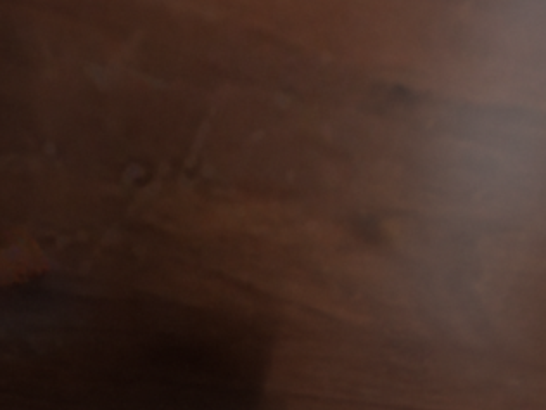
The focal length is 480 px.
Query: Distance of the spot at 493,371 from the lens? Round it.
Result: 13cm.
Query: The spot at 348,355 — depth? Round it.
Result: 13cm.
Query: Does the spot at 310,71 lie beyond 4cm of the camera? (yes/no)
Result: Yes.
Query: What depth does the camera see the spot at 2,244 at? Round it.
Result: 11cm.
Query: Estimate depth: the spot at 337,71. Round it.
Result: 10cm.
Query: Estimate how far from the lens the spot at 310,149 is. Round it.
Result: 10cm.
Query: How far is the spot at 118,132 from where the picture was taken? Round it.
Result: 10cm.
